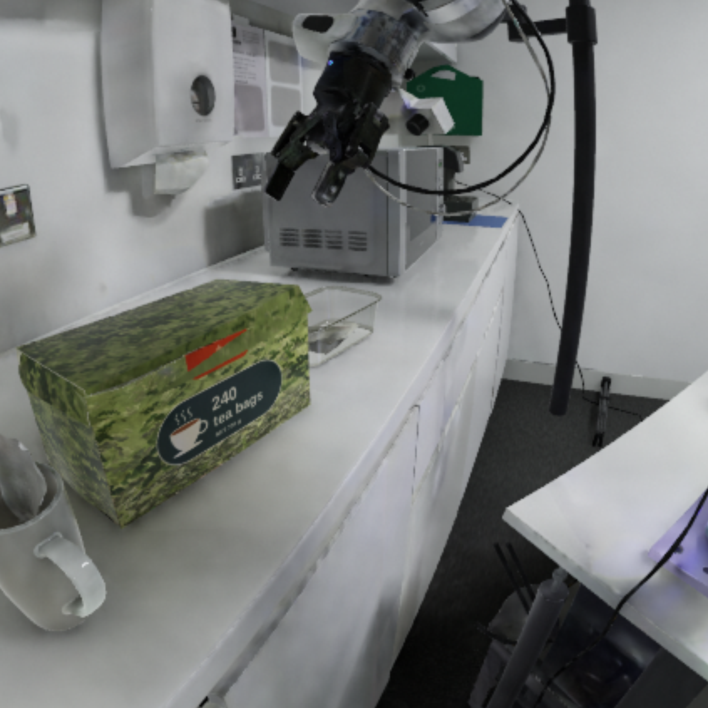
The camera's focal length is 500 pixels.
Calculate the distance from the tea box at pixel (206, 399) to the white mug at pixel (29, 576). Use cm. Tell me briefly. -> I get 20.9 centimetres.
Calculate the distance from the spot at (54, 94) to the towel dispenser at pixel (188, 39). Use cm. Tell me briefly. -> I get 24.9 centimetres.
Calculate the distance from the spot at (273, 397) to the tea bag at pixel (22, 481). Use cm. Tell me briefly. -> I get 26.7 centimetres.
